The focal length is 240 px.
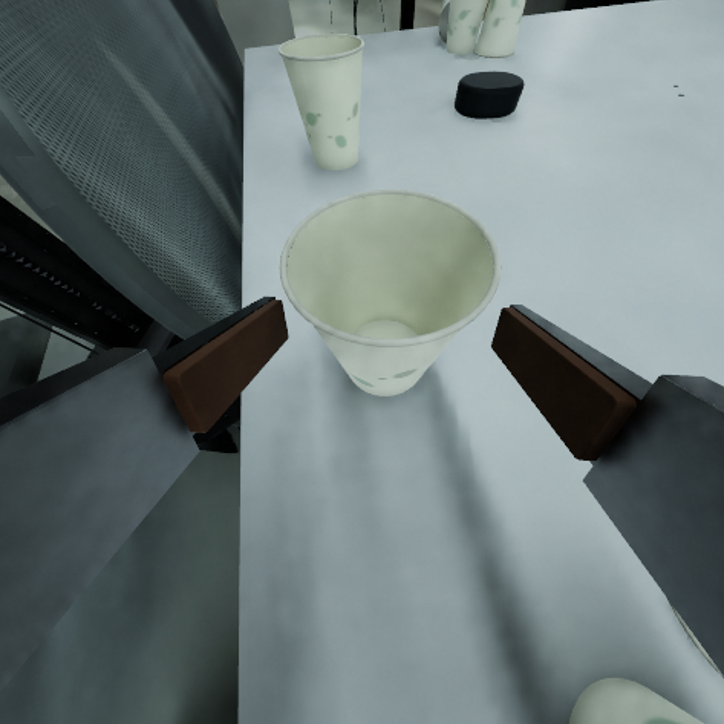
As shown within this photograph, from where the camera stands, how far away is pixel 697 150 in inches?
9.07

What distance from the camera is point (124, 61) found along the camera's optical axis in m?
0.180

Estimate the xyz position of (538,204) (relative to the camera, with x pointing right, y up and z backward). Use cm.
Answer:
(16.9, 15.2, -20.9)

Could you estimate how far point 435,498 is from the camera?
0.393ft

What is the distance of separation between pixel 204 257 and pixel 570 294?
27.4cm

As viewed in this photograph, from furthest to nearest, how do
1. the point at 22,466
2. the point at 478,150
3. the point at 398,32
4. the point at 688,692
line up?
1. the point at 398,32
2. the point at 478,150
3. the point at 688,692
4. the point at 22,466

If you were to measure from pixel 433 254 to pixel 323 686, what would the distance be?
180 mm

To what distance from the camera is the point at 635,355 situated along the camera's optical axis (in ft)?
0.463

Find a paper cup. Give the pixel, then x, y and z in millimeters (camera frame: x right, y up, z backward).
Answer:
(421, 262), at (31, 50, -114)

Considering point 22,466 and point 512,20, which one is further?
point 512,20

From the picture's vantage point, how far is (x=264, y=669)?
0.333 feet

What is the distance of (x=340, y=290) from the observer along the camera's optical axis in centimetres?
12.4

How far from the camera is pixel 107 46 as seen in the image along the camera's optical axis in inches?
6.64

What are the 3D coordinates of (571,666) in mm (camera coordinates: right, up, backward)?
(81, -116, -93)

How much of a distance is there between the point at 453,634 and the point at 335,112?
0.365 meters

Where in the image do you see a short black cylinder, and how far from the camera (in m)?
(478,88), 0.268 m

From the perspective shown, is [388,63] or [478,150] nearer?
[478,150]

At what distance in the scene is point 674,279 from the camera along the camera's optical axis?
6.41 inches

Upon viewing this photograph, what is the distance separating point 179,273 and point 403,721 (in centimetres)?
22.8
